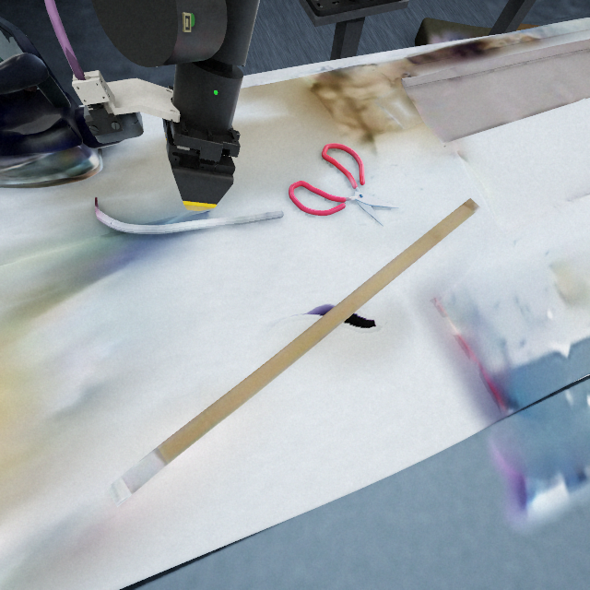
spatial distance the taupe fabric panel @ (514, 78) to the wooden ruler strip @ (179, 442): 84 centimeters
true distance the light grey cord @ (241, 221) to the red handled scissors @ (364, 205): 19 centimeters
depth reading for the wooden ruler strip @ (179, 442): 35 centimeters
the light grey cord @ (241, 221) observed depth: 43 centimeters
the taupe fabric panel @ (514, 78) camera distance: 58 centimeters
